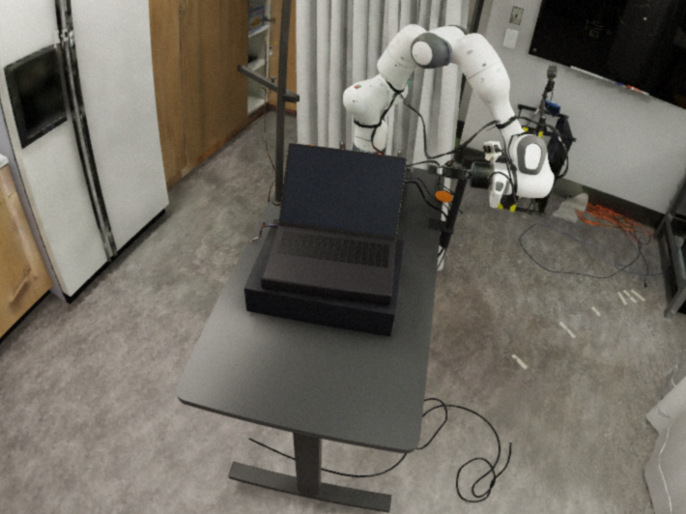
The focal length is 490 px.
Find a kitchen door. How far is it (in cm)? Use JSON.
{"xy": [14, 272], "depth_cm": 179.8}
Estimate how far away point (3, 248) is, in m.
1.699
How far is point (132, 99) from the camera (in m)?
2.110
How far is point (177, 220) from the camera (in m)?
2.744
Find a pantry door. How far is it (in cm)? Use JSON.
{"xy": [194, 25], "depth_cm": 254.0}
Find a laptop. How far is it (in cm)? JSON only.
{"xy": [323, 188], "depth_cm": 138.3}
